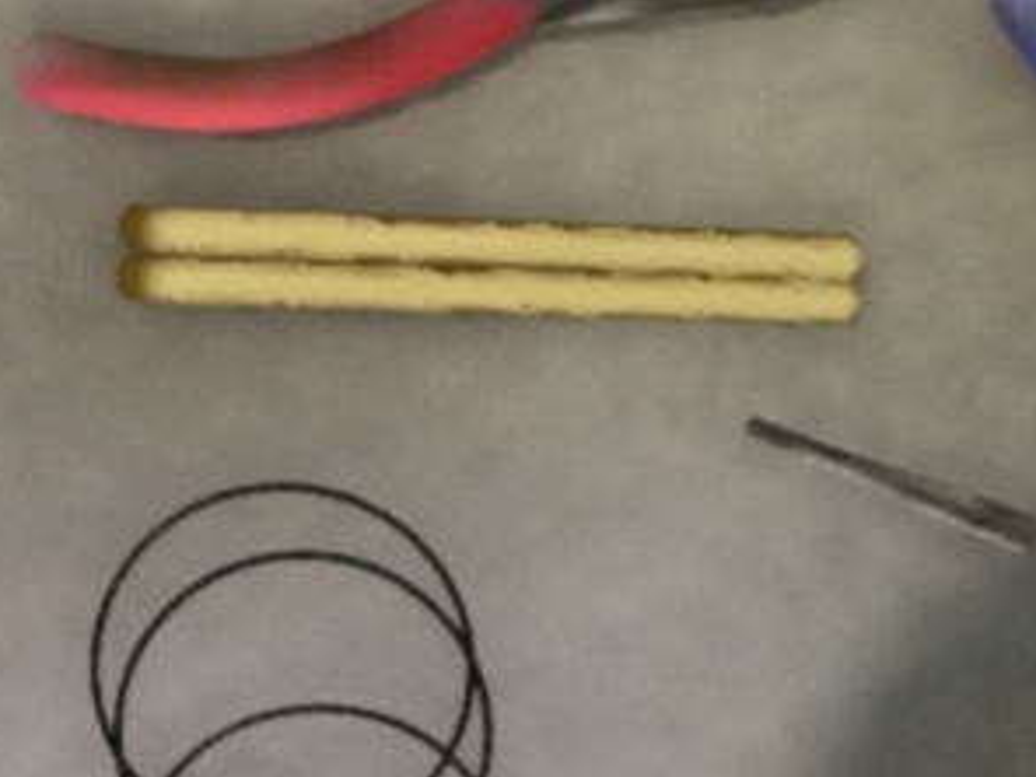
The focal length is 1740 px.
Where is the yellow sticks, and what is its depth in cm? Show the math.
Position in the image: (719, 257)
Opposite edges: (154, 253), (849, 282)
Span in the image = √((849 - 154)² + (282 - 253)²) = 696 px
Real span ≈ 10.3 cm
Depth = focal length × real span / span in the image = 1740 × 10.3 / 696 = 25.8 cm
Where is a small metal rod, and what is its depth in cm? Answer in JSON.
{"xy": [992, 512], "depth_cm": 26.4}
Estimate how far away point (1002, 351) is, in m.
0.266
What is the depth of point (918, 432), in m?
0.268
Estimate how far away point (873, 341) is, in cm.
26.6
